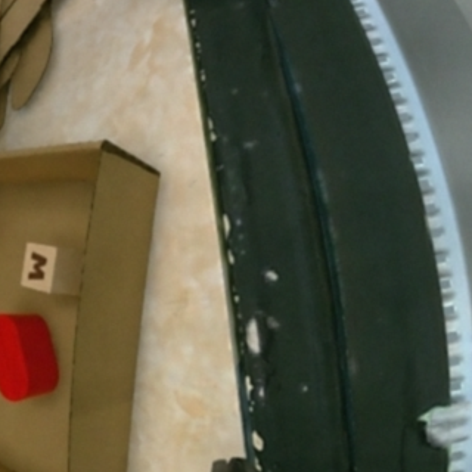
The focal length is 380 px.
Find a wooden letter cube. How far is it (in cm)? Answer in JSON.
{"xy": [53, 267], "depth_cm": 23.1}
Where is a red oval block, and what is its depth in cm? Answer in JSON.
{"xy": [11, 337], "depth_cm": 24.0}
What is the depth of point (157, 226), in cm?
24.3
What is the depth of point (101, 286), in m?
0.202
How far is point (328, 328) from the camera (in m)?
0.193
